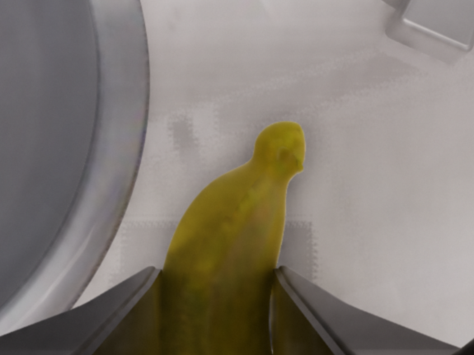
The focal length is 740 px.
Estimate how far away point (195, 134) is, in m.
0.16
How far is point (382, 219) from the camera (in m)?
0.16
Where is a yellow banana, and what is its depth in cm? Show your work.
Position in the image: (199, 261)
Opposite edges: (163, 267), (272, 277)
Size in pixels = sqrt((272 - 163)^2 + (277 - 267)^2) = 109 px
Real size: about 1.9 cm
Distance from the camera = focal length * real size / size in pixels = 740 * 1.9 / 109 = 12.9 cm
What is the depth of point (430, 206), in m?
0.16
